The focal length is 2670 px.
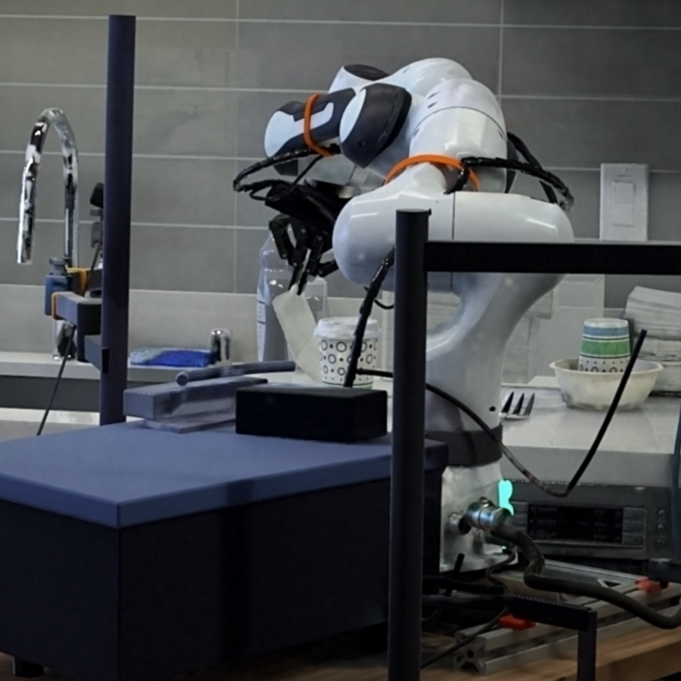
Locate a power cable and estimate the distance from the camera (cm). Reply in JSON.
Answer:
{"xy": [675, 535], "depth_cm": 327.0}

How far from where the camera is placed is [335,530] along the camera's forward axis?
252.3cm

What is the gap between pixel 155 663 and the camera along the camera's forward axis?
234.4cm

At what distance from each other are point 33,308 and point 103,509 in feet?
5.876

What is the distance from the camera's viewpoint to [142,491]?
233.7 cm

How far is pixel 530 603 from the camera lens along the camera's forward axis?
2.564 meters

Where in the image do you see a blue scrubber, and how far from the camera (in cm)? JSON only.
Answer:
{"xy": [195, 356], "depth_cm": 394.9}

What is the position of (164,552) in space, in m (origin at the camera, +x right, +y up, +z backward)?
(-0.154, -0.186, -2.341)

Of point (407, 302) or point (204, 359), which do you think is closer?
point (407, 302)

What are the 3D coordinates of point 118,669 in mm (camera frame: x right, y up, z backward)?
(-192, -285, -2310)

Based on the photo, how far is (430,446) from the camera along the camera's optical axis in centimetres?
262.8

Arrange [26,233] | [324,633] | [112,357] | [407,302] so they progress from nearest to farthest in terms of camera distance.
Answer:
[407,302] → [324,633] → [112,357] → [26,233]

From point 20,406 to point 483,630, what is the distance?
1.564 m

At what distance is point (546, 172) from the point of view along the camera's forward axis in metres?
2.958

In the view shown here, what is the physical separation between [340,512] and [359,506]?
0.030m

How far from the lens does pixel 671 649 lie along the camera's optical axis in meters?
2.696

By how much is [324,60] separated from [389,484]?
4.817 ft

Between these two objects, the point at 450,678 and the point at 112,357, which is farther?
the point at 112,357

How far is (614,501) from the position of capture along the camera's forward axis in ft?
10.877
